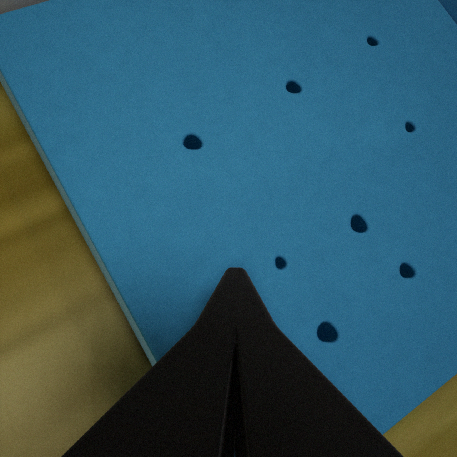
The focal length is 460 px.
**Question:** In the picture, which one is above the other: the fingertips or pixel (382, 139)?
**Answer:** pixel (382, 139)

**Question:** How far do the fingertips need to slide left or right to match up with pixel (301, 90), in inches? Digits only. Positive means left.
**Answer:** -1.0

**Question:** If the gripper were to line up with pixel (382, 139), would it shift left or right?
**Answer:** right

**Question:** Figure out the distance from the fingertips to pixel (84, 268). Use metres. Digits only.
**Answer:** 0.077

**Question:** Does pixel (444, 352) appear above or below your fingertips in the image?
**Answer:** below

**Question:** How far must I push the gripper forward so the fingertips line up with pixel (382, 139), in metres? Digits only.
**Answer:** 0.086

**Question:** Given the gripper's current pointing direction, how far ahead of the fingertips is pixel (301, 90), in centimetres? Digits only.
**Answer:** 9.6

